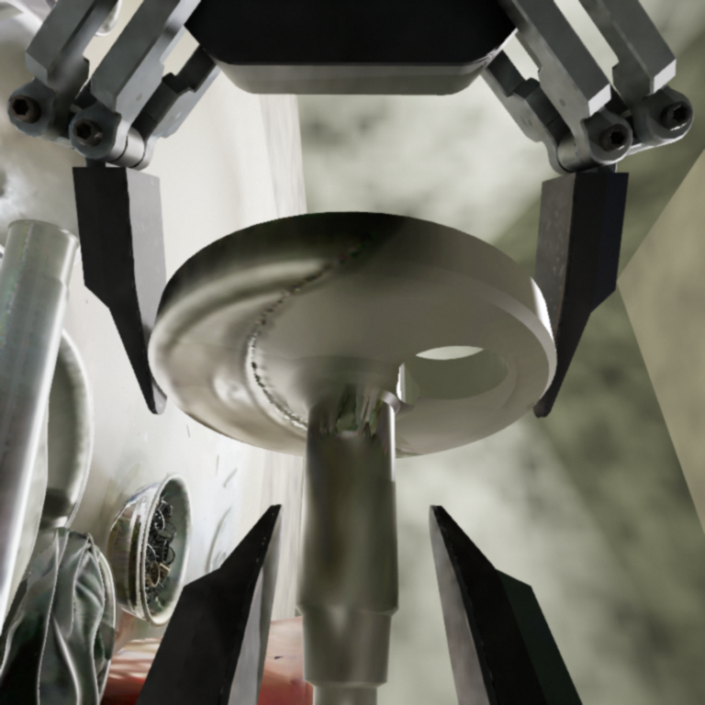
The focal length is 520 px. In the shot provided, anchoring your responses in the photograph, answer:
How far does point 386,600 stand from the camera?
0.100 m

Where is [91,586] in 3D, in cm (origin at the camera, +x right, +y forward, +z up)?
(-25.4, 50.8, -22.7)

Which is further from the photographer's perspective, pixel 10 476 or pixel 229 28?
pixel 10 476

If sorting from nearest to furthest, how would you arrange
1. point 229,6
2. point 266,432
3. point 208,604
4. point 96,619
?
point 208,604
point 229,6
point 266,432
point 96,619

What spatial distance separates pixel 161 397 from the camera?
0.445ft

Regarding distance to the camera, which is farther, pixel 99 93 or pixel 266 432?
pixel 266 432

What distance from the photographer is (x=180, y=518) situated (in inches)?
34.92

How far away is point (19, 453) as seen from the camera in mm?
167

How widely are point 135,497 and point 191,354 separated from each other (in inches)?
28.40

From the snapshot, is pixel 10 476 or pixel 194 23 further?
pixel 10 476

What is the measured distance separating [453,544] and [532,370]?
43 millimetres

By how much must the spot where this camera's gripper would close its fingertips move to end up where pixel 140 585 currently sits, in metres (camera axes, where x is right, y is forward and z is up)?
(-0.276, 0.555, -0.264)

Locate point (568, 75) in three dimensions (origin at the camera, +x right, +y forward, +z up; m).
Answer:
(0.043, 0.103, 0.054)

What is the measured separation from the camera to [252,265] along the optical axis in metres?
0.093

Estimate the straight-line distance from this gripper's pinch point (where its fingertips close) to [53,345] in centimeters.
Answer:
12.8

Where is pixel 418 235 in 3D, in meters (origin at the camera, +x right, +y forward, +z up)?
(0.012, 0.095, 0.021)

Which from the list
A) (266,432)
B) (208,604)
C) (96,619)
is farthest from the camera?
(96,619)

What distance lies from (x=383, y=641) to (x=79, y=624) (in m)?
0.529

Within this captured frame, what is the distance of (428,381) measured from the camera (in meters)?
0.137

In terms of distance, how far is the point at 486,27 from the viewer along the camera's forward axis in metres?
0.106

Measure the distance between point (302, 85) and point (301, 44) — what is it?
0.016 meters

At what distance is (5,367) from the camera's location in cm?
17.0

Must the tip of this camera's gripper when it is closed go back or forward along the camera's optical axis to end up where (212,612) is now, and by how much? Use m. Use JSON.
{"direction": "back", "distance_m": 0.041}

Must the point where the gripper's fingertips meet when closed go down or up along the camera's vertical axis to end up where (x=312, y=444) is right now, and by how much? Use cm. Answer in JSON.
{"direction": "up", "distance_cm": 1.8}

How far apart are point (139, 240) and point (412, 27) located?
2.95 inches

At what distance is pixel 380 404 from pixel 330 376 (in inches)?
0.53

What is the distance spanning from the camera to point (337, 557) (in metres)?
0.101
